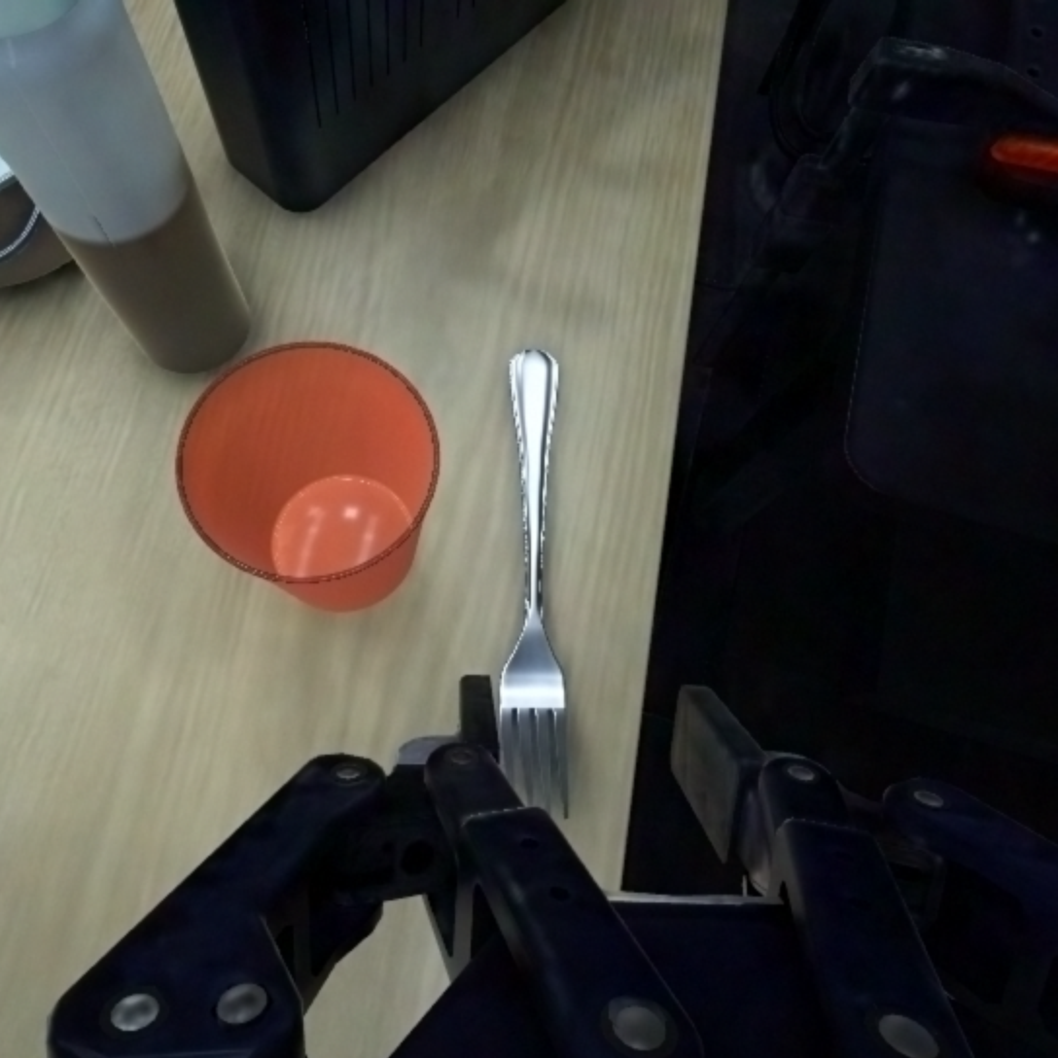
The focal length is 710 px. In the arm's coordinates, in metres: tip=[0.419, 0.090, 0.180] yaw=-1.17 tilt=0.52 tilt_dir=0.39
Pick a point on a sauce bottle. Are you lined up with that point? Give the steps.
Sauce bottle: pixel (102, 139)
Spot straight below the gripper: (530, 731)
Offset right in the image: about -0.130 m
Offset up in the image: about 0.143 m
Image right, in the arm's axes = (cos(yaw), sin(yaw)) = (cos(-1.17), sin(-1.17)) = (0.390, -0.921)
Image up, in the arm's axes = (-sin(yaw), cos(yaw)) = (0.921, 0.390)
Move = offset right * image right + offset up * image up = -0.130 * (0.390, -0.921) + 0.143 * (0.921, 0.390) = (0.081, 0.175) m
Target = tip + move = (0.419, 0.090) + (0.081, 0.175) = (0.500, 0.265) m
Distance to move = sqrt(0.081^2 + 0.175^2) = 0.193 m
Lined up (within 0.02 m)? 0.193 >= 0.02, so no
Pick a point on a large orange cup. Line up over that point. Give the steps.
Large orange cup: pixel (316, 479)
Spot straight below the gripper: (530, 731)
Offset right in the image: about -0.088 m
Offset up in the image: about 0.096 m
Image right, in the arm's axes = (cos(yaw), sin(yaw)) = (cos(-1.17), sin(-1.17)) = (0.390, -0.921)
Image up, in the arm's axes = (-sin(yaw), cos(yaw)) = (0.921, 0.390)
Move = offset right * image right + offset up * image up = -0.088 * (0.390, -0.921) + 0.096 * (0.921, 0.390) = (0.054, 0.118) m
Target = tip + move = (0.419, 0.090) + (0.054, 0.118) = (0.473, 0.208) m
Distance to move = sqrt(0.054^2 + 0.118^2) = 0.130 m
Lined up already (within 0.02 m)? 0.130 >= 0.02, so no
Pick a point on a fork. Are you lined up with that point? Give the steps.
Fork: pixel (531, 399)
Spot straight below the gripper: (530, 731)
Offset right in the image: about -0.001 m
Offset up in the image: about 0.136 m
Image right, in the arm's axes = (cos(yaw), sin(yaw)) = (cos(-1.17), sin(-1.17)) = (0.390, -0.921)
Image up, in the arm's axes = (-sin(yaw), cos(yaw)) = (0.921, 0.390)
Move = offset right * image right + offset up * image up = -0.001 * (0.390, -0.921) + 0.136 * (0.921, 0.390) = (0.125, 0.054) m
Target = tip + move = (0.419, 0.090) + (0.125, 0.054) = (0.544, 0.144) m
Distance to move = sqrt(0.125^2 + 0.054^2) = 0.136 m
Lined up (within 0.02 m)? 0.136 >= 0.02, so no
